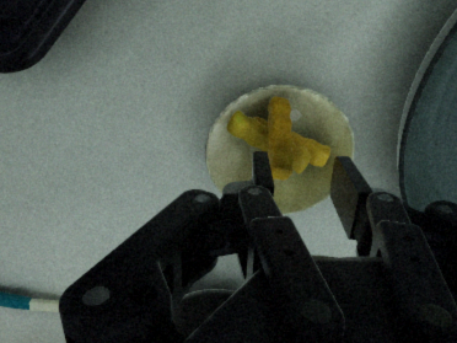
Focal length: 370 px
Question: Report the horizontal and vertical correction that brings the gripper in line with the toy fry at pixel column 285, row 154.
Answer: It needs 4 millimetres left and 1 millimetre up.

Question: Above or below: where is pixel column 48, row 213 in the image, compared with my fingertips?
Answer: Pixel column 48, row 213 appears below the fingertips in the image.

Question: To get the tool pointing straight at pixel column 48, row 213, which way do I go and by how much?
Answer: The offset is 170 millimetres left and 70 millimetres down.

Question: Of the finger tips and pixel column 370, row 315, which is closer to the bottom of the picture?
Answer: Pixel column 370, row 315 is nearer the bottom of the picture than the finger tips.

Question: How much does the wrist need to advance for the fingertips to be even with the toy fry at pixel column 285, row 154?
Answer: About 18 millimetres.

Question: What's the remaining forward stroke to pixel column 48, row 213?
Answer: I'd say 74 millimetres.

